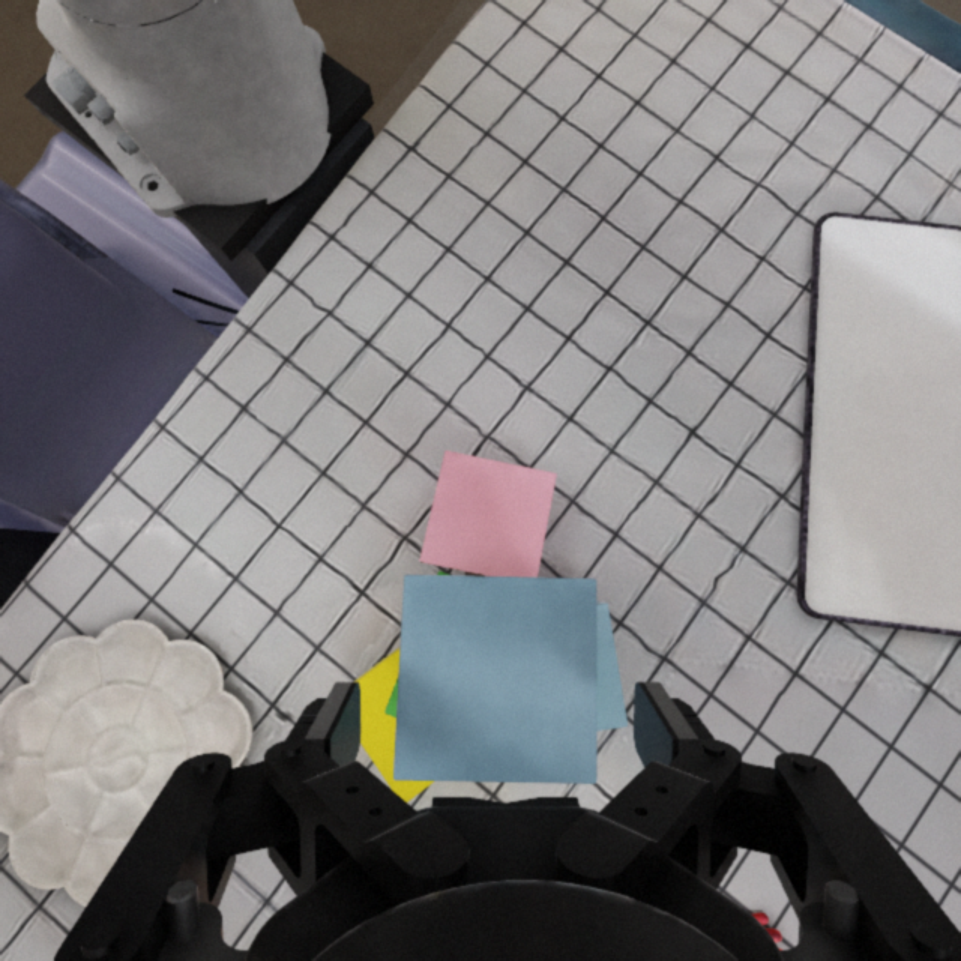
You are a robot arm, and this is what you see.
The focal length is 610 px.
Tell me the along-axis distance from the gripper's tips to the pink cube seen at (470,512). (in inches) About 6.8 in, forward only.
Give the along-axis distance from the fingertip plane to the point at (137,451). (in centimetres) 25.3 cm in the pointing direction.
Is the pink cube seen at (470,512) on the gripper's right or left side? Left for the pink cube seen at (470,512).
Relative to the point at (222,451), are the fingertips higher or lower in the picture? The fingertips are lower in the picture.
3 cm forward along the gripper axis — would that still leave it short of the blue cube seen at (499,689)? no
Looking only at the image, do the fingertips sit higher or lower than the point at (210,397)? In the image, the fingertips appear lower than the point at (210,397).
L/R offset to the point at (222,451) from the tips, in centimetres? Around 19.2 cm left.
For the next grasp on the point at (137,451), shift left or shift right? My answer: left.
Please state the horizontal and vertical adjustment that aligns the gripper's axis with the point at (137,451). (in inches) Move 10.0 in left and 2.7 in up.
